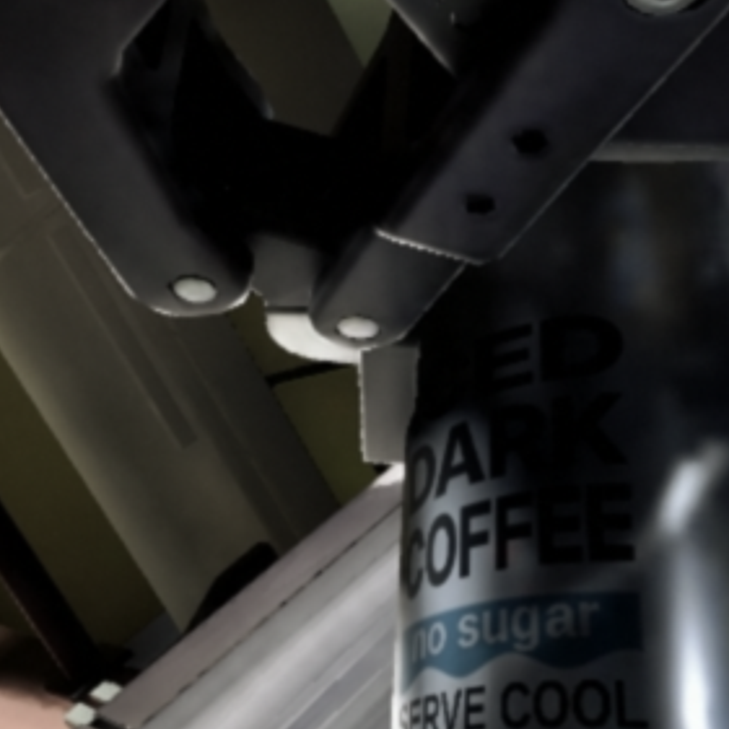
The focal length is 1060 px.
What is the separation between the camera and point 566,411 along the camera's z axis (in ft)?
0.404

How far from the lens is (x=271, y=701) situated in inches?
7.89

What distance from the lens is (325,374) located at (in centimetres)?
175.0

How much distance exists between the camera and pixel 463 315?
0.139 m

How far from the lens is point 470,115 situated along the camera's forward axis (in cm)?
8.5

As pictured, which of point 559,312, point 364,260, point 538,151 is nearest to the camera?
point 538,151

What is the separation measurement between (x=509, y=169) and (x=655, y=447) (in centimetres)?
4.3

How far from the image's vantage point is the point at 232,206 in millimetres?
115

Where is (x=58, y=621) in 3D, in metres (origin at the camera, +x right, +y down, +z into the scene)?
(-0.240, 0.202, 0.819)

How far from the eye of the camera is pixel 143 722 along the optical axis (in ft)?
0.716

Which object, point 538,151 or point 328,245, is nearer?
point 538,151

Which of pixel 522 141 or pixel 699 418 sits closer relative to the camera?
pixel 522 141

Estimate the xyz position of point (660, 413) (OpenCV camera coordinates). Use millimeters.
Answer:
(33, 6, 121)

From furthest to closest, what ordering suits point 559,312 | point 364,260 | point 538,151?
point 559,312 > point 364,260 > point 538,151

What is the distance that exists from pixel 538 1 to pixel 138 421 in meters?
2.073

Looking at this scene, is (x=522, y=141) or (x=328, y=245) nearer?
(x=522, y=141)

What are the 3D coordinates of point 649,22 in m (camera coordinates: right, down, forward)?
(0.020, -0.024, 0.075)

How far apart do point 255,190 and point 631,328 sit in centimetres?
4.7

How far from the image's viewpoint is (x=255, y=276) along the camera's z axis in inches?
4.85

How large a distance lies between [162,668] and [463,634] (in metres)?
0.139

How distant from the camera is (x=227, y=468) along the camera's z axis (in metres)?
1.913

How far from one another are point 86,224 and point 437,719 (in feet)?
0.213

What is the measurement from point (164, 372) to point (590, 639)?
1.816 meters
